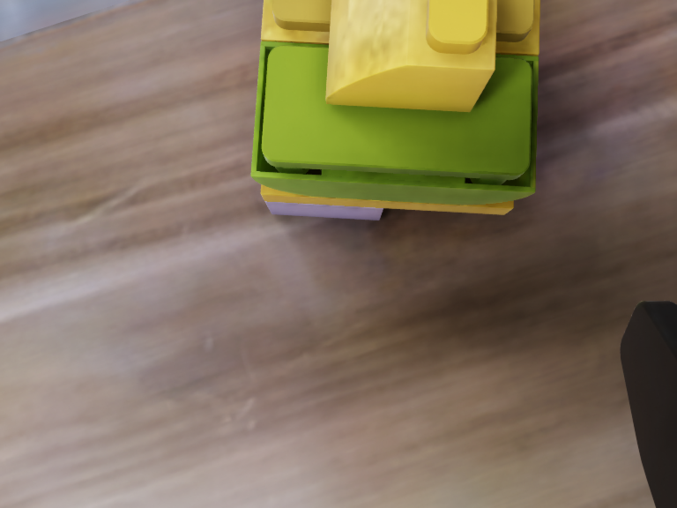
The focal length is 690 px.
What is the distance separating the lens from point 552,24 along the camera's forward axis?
211 millimetres

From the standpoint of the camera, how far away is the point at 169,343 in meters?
0.199

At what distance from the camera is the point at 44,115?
20.7 cm

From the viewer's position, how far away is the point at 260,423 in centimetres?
19.7

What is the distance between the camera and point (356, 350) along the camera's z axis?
19.9 cm

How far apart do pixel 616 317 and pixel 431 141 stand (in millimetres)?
89

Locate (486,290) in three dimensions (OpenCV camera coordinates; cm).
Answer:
(4.3, 1.1, 20.1)

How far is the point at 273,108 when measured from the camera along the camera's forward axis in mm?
152

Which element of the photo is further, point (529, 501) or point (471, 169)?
point (529, 501)

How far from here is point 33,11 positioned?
0.693 feet

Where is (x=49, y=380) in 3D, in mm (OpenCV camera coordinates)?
(-83, 36, 198)

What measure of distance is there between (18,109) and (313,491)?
0.465ft

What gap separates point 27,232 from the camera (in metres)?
0.203

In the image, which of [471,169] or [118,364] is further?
[118,364]

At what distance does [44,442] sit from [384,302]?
4.11 inches

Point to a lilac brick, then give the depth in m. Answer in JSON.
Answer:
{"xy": [273, 205], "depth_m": 0.189}

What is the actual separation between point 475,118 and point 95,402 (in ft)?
0.429

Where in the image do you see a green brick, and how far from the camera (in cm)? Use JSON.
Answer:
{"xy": [295, 108], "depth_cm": 15.2}
